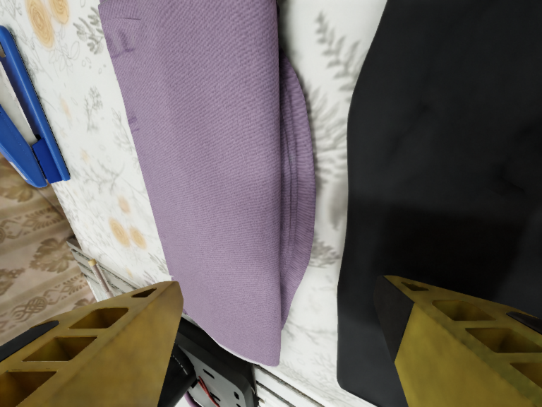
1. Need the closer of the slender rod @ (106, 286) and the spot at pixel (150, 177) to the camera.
the spot at pixel (150, 177)
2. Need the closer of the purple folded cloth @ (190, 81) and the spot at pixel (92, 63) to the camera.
the purple folded cloth @ (190, 81)
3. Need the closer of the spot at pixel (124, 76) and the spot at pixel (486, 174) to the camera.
the spot at pixel (486, 174)
